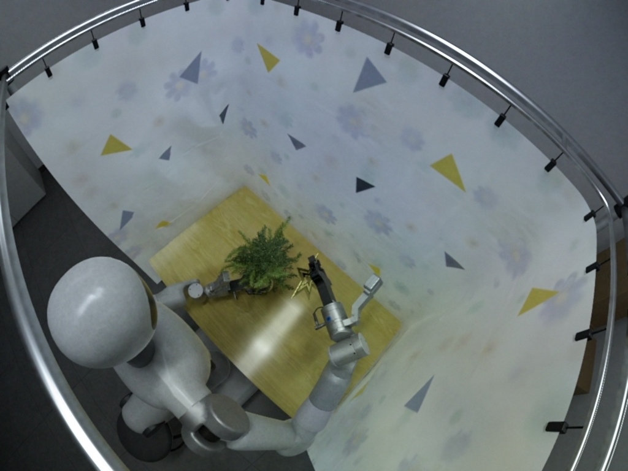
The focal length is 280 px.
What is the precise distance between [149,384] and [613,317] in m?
0.767

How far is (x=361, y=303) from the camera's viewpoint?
2.102ft

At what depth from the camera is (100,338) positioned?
0.262 metres

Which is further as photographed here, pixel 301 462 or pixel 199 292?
pixel 301 462

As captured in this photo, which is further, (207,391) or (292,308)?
(292,308)

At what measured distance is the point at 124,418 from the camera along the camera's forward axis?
69.8 centimetres

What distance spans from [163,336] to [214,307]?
0.568 m

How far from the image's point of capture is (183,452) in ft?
4.123

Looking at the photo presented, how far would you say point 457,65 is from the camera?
0.373 meters

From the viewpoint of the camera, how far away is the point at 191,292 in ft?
3.107

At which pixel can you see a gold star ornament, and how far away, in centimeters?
(308, 284), 76.3 centimeters

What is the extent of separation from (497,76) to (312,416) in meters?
0.855

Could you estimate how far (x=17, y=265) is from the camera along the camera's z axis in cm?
13.0

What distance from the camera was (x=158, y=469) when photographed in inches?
45.47

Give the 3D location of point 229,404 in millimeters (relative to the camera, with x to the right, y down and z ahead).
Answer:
(-179, 359, 499)

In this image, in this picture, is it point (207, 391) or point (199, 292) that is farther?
point (199, 292)

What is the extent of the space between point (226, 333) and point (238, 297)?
0.518 ft

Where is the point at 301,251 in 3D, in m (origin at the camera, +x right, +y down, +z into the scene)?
(-0.055, 0.069, 1.225)
